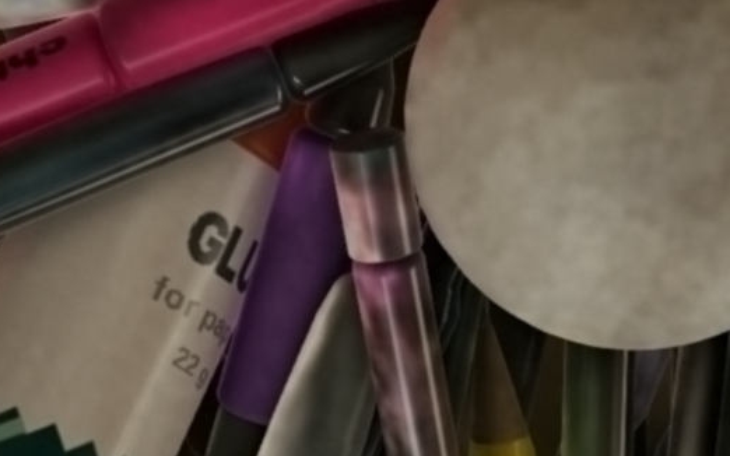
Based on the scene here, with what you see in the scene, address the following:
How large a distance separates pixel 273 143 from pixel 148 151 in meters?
0.016

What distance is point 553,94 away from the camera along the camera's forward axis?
0.521 feet

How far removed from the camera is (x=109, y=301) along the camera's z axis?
0.614 feet

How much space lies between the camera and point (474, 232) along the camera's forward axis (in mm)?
168

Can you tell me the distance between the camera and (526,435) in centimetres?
20.3

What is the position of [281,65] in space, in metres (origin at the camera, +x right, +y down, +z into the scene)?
(-0.008, -0.016, 0.185)

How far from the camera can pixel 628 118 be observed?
0.157 m

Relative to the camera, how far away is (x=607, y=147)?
15.7 centimetres

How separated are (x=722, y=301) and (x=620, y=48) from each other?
25 mm

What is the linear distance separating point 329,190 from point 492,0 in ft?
0.111

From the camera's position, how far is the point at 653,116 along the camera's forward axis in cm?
15.6

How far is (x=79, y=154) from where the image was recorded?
0.601 ft

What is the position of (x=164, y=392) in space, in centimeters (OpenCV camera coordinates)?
(-2.0, 1.6, 19.0)
